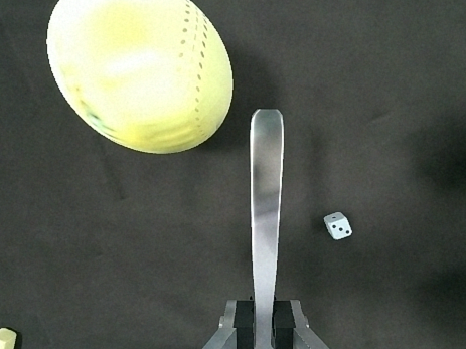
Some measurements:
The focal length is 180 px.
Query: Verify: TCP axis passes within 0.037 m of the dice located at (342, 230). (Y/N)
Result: N
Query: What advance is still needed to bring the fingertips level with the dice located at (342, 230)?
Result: About 5.0 cm.
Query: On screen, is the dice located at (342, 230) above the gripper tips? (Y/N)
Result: Y.
